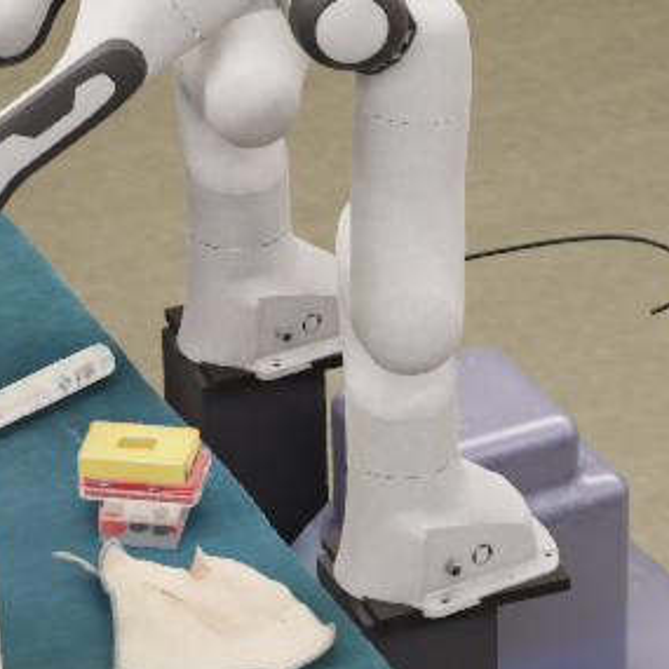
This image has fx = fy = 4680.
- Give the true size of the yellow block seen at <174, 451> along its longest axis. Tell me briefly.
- It measures roughly 0.12 m.
